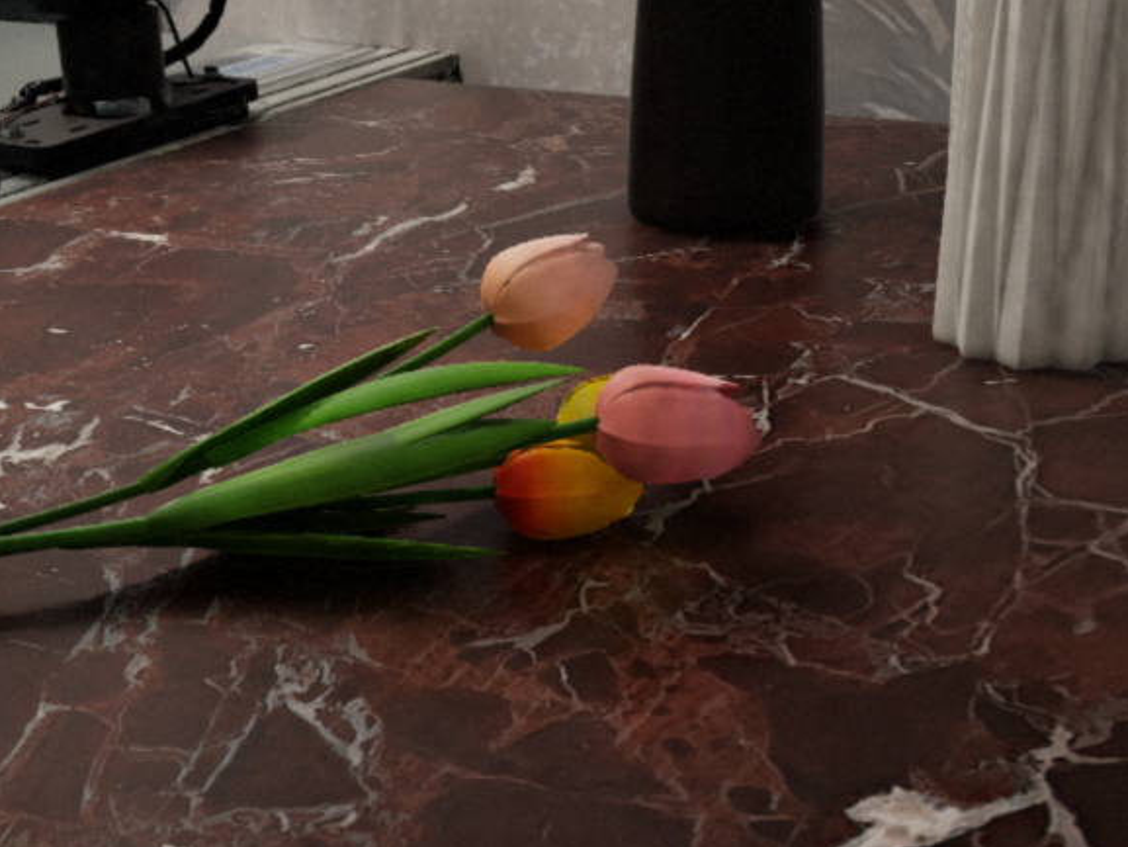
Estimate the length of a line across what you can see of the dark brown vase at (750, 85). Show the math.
Physical size ≈ 9.1 cm
Edge pixels: (631, 85), (824, 85)
Size in pixels = 824 − 631 = 193 px
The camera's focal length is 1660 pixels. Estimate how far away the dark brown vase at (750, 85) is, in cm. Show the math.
Depth = focal length × physical size / size in pixels = 1660 × 9.1 / 193 = 78.3 cm
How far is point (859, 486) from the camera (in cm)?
53.8
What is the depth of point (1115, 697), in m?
0.417
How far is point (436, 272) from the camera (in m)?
0.766
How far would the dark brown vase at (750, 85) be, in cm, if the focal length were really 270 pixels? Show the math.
Depth = focal length × physical size / size in pixels = 270 × 9.1 / 193 = 12.7 cm
